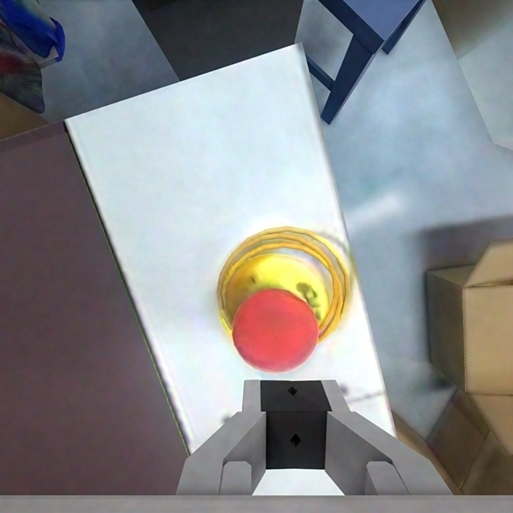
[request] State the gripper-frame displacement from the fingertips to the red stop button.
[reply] 0.5 centimetres to the left, 0.9 centimetres up and 4.6 centimetres forward, gripper frame.
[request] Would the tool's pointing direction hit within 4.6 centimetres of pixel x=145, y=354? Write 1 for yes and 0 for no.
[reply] 0
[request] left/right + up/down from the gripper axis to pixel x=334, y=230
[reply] The in-plane displacement from the gripper axis to pixel x=334, y=230 amounts to 3.4 centimetres to the right and 4.9 centimetres up.
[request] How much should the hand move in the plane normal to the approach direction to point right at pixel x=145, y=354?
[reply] The sideways and vertical offset from the gripper's axis to pixel x=145, y=354 is 7.9 centimetres to the left and 2.8 centimetres down.
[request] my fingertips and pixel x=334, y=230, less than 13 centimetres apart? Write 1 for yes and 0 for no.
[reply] 1
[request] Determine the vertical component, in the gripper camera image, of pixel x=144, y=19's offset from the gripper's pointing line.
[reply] Approximately 20.6 centimetres up.
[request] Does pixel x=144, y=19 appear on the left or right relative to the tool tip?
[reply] Easy: left.
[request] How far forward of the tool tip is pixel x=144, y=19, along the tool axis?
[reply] That'd be 16.8 centimetres.
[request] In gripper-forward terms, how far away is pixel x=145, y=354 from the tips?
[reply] About 8.1 centimetres, forward only.
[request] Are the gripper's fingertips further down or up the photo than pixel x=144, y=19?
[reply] The gripper's fingertips are further down in the photo.
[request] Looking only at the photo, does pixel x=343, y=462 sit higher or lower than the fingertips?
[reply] In the photo, pixel x=343, y=462 appears lower than the fingertips.
